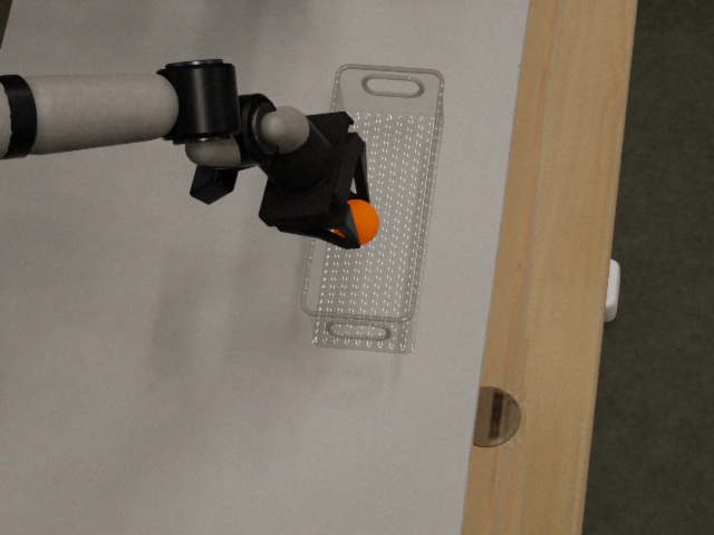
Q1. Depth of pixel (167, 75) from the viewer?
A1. roughly 2.05 m

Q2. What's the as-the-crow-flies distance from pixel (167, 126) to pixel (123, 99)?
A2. roughly 0.05 m

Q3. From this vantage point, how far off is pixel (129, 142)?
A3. roughly 2.04 m

